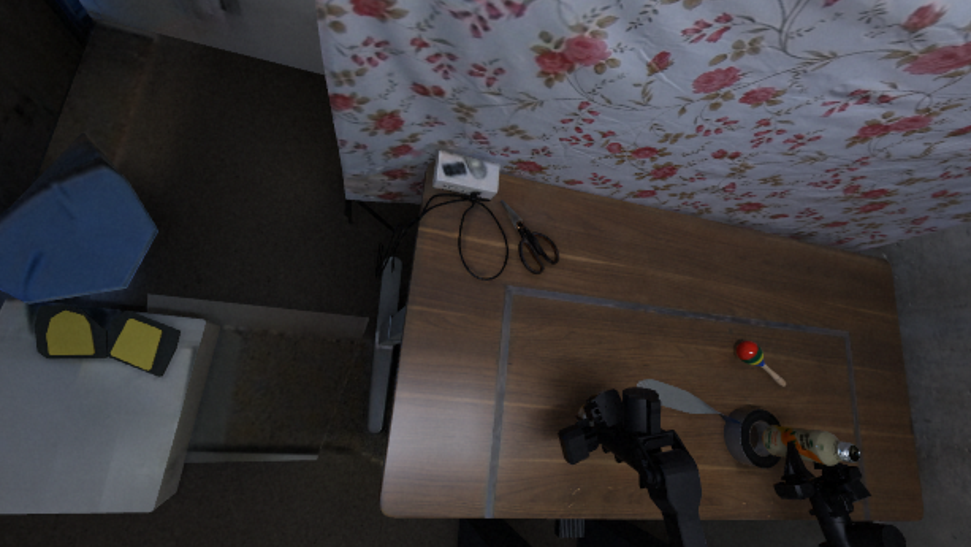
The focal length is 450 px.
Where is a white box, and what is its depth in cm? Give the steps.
Pixel: (485, 175)
Edge pixels: (434, 168), (498, 182)
Apparent span = sqrt((498 - 434)^2 + (182 - 168)^2) = 66 px
True span: about 14.5 cm
Depth = focal length * true span / apparent span = 450 * 14.5 / 66 = 98.9 cm
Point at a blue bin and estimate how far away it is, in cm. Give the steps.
Pixel: (64, 221)
Edge pixels: (19, 196), (110, 290)
Apparent span = sqrt((110 - 19)^2 + (290 - 196)^2) = 131 px
True span: about 32.2 cm
Depth = focal length * true span / apparent span = 450 * 32.2 / 131 = 110.6 cm
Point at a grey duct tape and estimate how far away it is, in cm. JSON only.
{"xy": [742, 447], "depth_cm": 103.3}
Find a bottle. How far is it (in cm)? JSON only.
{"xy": [816, 444], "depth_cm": 90.6}
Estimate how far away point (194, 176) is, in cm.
164.3
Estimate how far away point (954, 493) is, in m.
1.176
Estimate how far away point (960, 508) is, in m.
1.160
